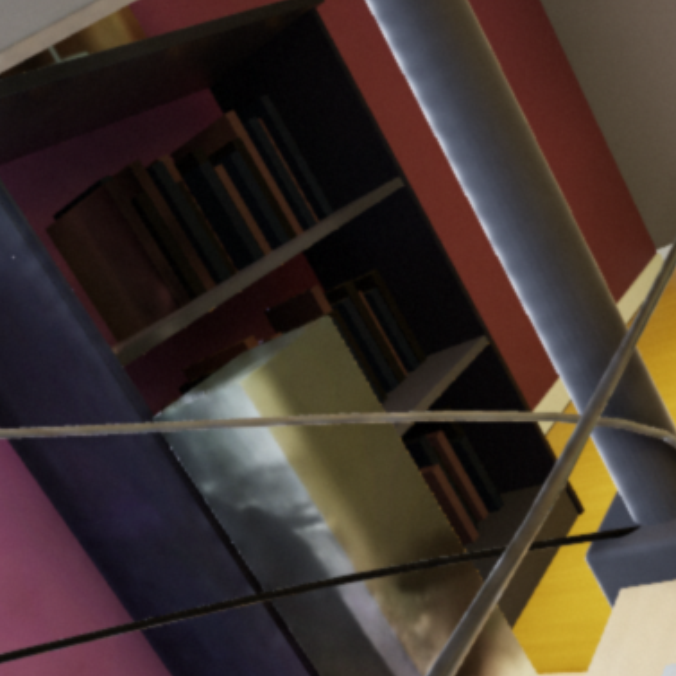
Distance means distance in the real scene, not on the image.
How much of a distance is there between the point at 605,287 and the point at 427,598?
1.106m

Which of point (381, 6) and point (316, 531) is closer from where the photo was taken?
point (381, 6)

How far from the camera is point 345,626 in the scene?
1.335 m

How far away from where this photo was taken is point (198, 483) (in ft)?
4.486

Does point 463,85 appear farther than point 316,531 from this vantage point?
No

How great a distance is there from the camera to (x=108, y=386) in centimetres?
135.9

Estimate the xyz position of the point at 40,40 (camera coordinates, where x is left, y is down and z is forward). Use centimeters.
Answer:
(9.2, -9.2, 29.6)

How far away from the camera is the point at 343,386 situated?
1.360 m

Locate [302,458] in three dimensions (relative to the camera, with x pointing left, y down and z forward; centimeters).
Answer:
(4.9, 16.7, 125.7)

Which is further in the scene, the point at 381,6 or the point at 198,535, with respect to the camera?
the point at 198,535

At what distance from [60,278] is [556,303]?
1119mm

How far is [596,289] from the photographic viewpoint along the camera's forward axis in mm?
321

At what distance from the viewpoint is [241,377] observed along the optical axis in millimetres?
1254

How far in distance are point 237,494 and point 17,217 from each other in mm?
496

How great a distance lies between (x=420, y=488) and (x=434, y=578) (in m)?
0.140

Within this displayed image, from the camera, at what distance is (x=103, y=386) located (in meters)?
1.367

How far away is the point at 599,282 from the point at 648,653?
0.423 ft

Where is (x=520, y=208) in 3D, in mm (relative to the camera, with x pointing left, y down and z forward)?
(-63, -44, 313)

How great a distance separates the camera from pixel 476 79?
1.007ft

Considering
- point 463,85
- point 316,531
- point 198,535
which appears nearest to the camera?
point 463,85

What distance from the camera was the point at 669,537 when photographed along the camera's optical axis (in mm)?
323

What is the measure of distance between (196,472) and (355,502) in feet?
0.805

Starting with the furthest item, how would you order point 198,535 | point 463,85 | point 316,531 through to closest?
point 198,535
point 316,531
point 463,85
